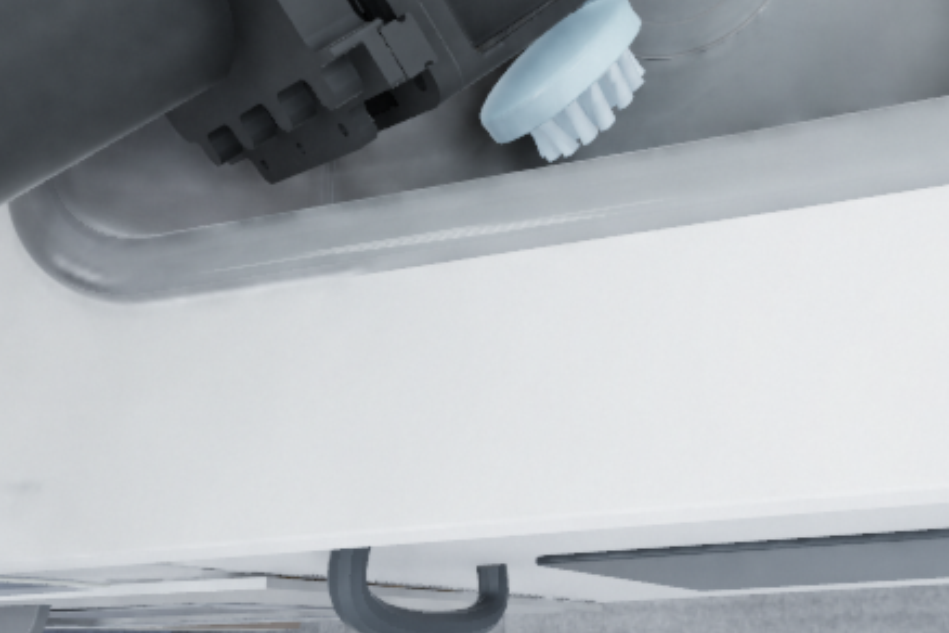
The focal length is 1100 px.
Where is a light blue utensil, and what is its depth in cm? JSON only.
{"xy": [568, 107], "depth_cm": 23.1}
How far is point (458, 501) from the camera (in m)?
0.174
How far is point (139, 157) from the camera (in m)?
0.238
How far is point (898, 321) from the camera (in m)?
0.161
